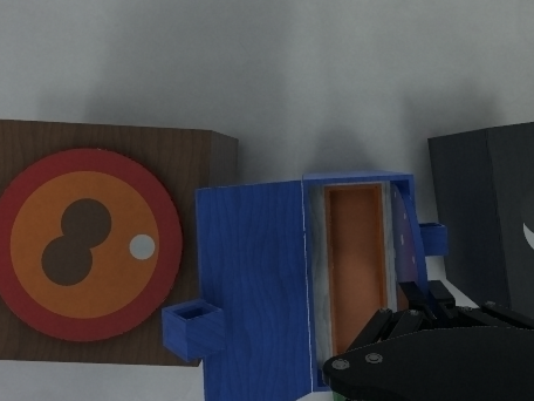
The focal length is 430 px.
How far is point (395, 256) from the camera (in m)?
0.231
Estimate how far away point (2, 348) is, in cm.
20.9
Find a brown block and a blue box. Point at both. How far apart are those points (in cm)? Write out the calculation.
Brown block: at (1, 332), depth ≈ 21.0 cm
Blue box: at (342, 210), depth ≈ 23.5 cm
Difference across the image ≈ 17.5 cm
Depth difference = 23.5 − 21.0 = 2.5 cm
Total distance = √(difference across the image² + depth difference²) = √(17.5² + 2.5²) = 17.7 cm
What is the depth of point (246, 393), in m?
0.183
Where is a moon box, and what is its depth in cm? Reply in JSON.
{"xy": [531, 199], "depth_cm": 20.9}
